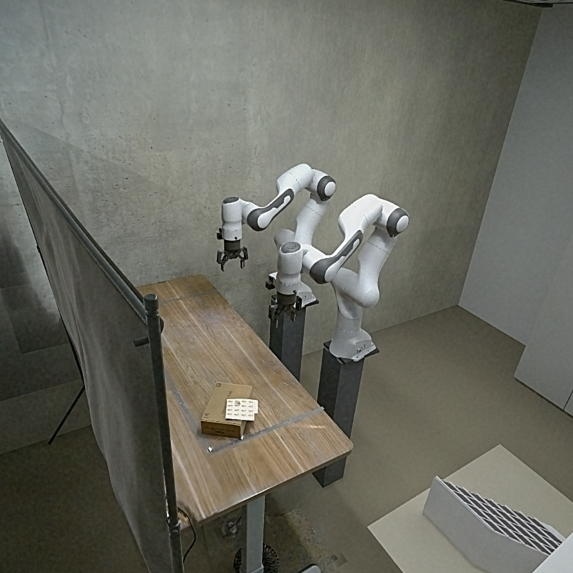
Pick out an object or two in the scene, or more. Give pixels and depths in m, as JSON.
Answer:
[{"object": "brown cardboard box", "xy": [214, 414], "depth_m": 1.551}, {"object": "slotted gray box", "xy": [527, 544], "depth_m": 1.829}]

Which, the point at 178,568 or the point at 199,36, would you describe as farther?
the point at 199,36

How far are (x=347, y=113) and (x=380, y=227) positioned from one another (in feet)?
4.017

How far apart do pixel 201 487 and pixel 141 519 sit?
31.8 cm

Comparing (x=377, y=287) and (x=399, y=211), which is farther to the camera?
(x=377, y=287)

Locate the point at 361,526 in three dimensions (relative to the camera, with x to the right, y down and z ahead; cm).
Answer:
(38.5, 122.7, 218.2)

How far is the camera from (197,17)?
2060 mm

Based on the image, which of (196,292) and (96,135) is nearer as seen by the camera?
(96,135)

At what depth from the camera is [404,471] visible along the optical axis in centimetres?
249.4

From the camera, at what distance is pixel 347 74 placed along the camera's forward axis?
8.427 ft

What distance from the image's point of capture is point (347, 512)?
88.59 inches

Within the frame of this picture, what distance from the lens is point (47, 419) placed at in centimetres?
253.4

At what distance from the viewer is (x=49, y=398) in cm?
248.7

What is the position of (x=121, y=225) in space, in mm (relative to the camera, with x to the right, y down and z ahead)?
(-836, -308, 2285)

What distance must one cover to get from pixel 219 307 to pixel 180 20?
1.330m

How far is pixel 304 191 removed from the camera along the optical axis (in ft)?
9.076

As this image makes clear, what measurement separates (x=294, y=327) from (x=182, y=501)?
1.228 metres

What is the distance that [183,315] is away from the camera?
2237 millimetres
